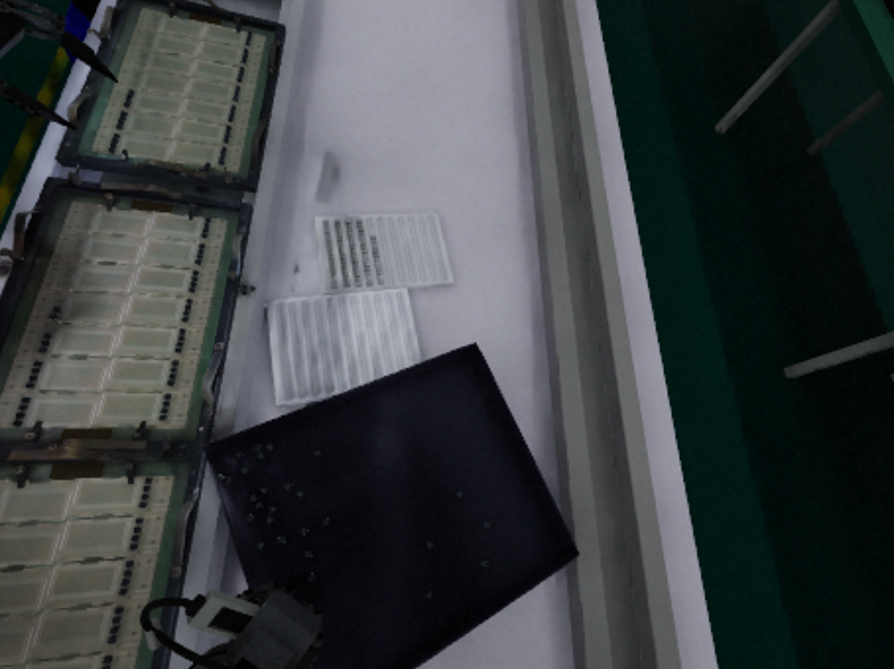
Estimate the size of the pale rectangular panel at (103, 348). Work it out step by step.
Physical size ≈ 30.0 cm
Opposite edges: (87, 426), (132, 210)
Size in pixels = sqrt((132 - 87)^2 + (426 - 210)^2) = 221 px
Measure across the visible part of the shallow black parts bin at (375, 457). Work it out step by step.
Physical size ≈ 33.7 cm
Opposite edges: (341, 393), (440, 651)
Size in pixels = sqrt((440 - 341)^2 + (651 - 393)^2) = 276 px
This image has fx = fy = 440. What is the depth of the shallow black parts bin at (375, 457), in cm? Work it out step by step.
Distance from the camera = focal length * physical size / size in pixels = 440 * 33.7 / 276 = 53.7 cm
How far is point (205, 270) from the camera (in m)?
0.615
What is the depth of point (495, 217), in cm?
86.6
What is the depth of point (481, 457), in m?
0.625
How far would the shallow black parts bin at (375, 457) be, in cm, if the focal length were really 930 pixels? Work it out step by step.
Distance from the camera = focal length * physical size / size in pixels = 930 * 33.7 / 276 = 113.6 cm
